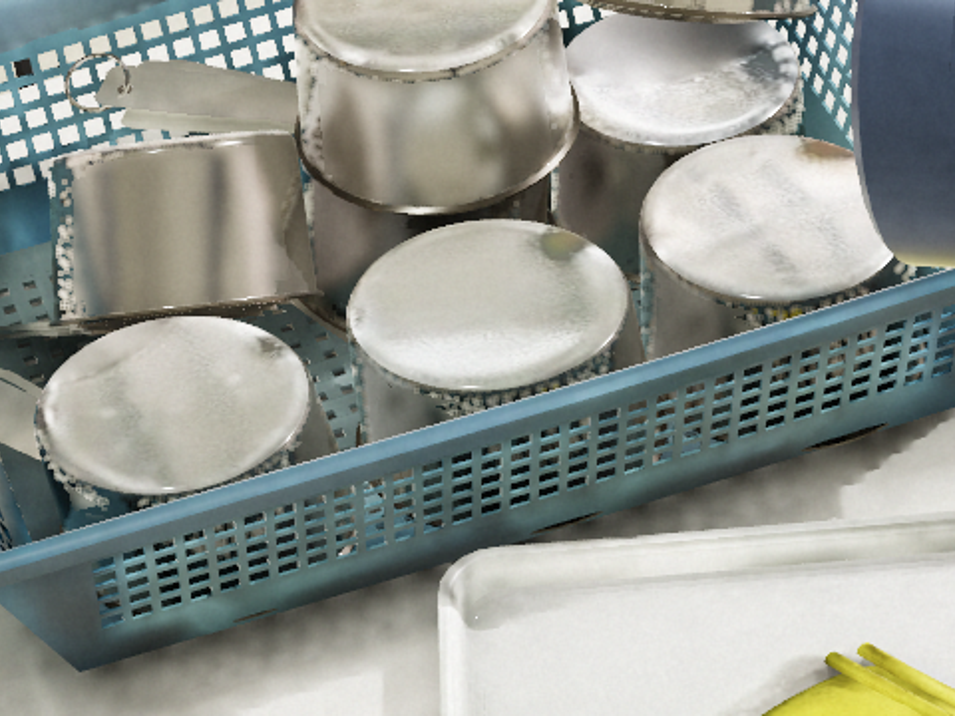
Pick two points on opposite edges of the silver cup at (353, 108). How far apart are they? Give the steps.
True size ≈ 16.1 cm
Edge pixels: (77, 108), (578, 108)
Apparent size = 578 - 77 = 501 px
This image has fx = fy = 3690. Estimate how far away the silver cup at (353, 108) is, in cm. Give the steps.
Distance from the camera = focal length * true size / apparent size = 3690 * 16.1 / 501 = 118.6 cm
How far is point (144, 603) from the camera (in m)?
1.028
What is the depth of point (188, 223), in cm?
107.9
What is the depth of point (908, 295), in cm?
103.0
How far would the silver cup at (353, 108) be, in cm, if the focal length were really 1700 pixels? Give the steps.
Distance from the camera = focal length * true size / apparent size = 1700 * 16.1 / 501 = 54.6 cm
